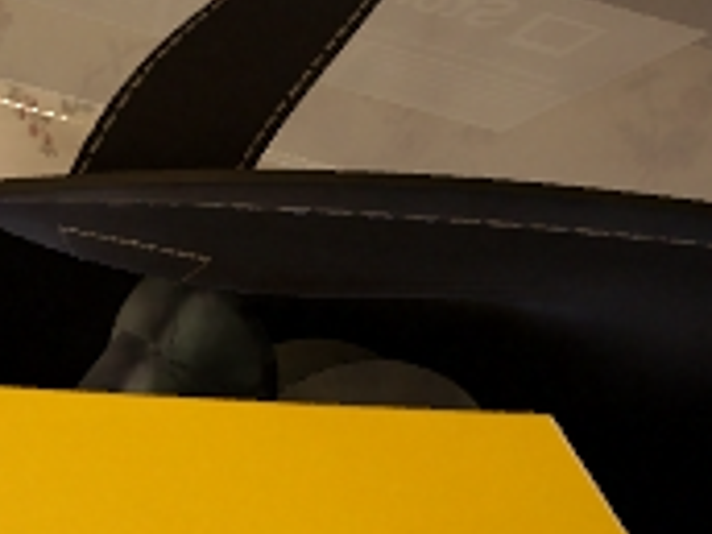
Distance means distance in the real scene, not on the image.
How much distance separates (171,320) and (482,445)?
0.190 m

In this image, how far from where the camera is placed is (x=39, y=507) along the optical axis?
6.9 centimetres

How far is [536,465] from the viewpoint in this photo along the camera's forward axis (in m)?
0.084

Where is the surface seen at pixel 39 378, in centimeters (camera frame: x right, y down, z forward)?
(-14.5, 5.2, 36.8)

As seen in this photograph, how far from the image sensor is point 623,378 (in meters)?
0.252

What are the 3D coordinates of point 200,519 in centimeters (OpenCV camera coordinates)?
(-1.4, 2.2, 7.3)

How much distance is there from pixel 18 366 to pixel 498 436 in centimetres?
32.8

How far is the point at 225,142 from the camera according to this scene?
14.6cm

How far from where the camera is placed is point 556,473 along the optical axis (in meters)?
0.084

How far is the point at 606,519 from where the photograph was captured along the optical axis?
0.083 m

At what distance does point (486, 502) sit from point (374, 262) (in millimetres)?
54

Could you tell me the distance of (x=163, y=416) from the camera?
0.075 metres

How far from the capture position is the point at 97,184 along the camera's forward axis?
3.41 inches
